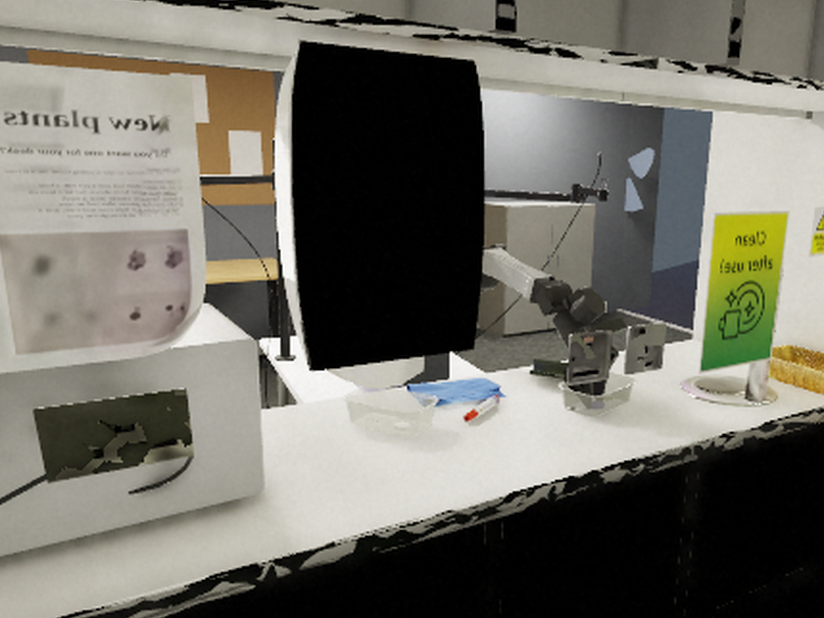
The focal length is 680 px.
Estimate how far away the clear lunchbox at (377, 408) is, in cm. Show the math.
True size ≈ 17.1 cm
Edges: (345, 402), (431, 418)
Size in the image = √((431 − 345)² + (418 − 402)²) = 87 px
Depth = focal length × true size ÷ size in the image = 680 × 17.1 ÷ 87 = 133.7 cm
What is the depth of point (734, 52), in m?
1.127
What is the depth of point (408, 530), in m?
1.023
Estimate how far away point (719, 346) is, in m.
1.268
